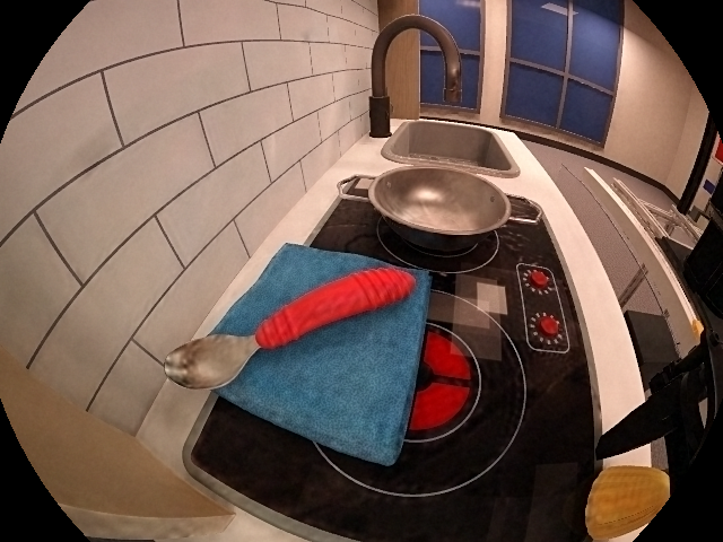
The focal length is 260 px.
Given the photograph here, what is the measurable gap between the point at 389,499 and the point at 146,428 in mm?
127

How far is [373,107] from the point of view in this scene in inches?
13.48

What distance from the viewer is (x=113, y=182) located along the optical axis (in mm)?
72

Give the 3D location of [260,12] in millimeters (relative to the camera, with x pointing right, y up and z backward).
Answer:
(-71, 182, -112)

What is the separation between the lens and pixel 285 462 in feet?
0.276

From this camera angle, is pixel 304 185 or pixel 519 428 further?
pixel 304 185

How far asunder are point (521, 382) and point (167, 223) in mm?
190

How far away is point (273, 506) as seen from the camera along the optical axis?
0.229 ft

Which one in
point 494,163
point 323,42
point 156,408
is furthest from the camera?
point 494,163

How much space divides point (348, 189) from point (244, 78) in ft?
0.450

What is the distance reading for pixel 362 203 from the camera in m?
0.218

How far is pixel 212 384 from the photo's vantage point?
9.7 cm

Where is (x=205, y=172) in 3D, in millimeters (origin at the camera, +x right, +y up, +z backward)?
(-89, 56, -124)

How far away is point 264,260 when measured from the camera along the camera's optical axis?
0.589 ft

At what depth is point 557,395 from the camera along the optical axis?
0.302ft

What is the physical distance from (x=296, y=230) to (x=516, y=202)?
0.201 metres

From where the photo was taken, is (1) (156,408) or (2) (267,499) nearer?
(2) (267,499)
